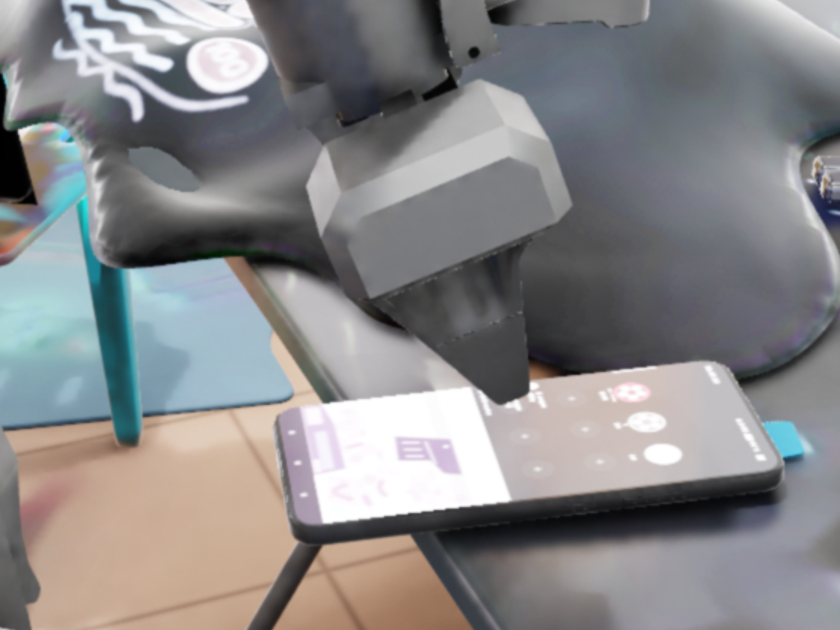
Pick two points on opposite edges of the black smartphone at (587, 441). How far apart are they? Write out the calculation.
Physical size ≈ 16.3 cm
Edge pixels: (280, 479), (761, 421)
Apparent size = sqrt((761 - 280)^2 + (479 - 421)^2) = 484 px
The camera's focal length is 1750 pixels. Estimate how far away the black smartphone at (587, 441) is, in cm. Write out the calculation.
Depth = focal length * physical size / apparent size = 1750 * 16.3 / 484 = 58.9 cm
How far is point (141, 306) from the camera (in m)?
2.023
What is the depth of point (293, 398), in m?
1.862
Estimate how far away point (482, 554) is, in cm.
55.0
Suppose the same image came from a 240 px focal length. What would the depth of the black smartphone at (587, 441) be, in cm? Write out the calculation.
Depth = focal length * physical size / apparent size = 240 * 16.3 / 484 = 8.1 cm
